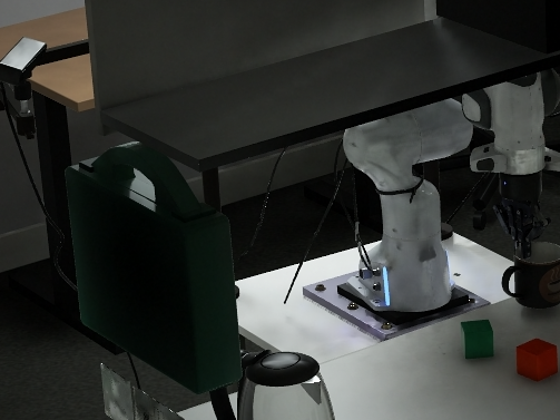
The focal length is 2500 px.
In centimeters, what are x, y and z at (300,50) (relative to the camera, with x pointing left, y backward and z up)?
(-3.0, -376.3, 23.9)

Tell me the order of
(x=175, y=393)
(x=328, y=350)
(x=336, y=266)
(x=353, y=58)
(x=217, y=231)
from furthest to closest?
(x=175, y=393) > (x=336, y=266) > (x=328, y=350) > (x=353, y=58) > (x=217, y=231)

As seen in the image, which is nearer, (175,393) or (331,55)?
(331,55)

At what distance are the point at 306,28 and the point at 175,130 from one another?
0.386 metres

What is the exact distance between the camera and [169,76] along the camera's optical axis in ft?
11.895

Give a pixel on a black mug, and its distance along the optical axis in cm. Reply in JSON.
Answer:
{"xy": [536, 287], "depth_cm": 441.4}

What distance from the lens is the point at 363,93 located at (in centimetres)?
355.7

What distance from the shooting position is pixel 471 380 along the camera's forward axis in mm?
4219

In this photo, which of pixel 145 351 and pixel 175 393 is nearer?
pixel 145 351

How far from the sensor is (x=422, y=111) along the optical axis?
184.35 inches

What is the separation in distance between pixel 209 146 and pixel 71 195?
392 mm

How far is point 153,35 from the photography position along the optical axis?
3.588 metres

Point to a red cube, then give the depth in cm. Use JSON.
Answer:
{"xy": [531, 358], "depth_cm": 418.9}

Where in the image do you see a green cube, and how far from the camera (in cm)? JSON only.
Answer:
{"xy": [473, 345], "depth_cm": 428.5}

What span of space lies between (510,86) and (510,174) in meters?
0.167

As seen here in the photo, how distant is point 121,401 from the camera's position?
3749mm

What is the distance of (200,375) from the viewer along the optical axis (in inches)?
139.03

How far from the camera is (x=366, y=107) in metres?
3.499

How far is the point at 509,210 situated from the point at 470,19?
72.4 centimetres

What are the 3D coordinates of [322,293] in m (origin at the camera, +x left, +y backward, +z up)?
(-0.083, -4.926, -0.164)
